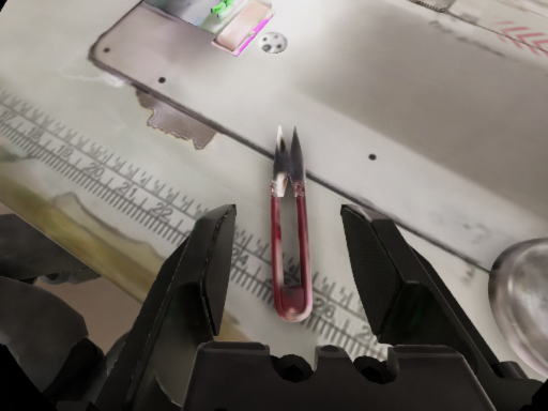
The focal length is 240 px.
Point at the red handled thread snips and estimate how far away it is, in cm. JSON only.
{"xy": [292, 306], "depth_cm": 11.4}
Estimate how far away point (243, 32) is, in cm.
17.9
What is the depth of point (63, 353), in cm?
18.9
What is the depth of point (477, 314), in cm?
12.1
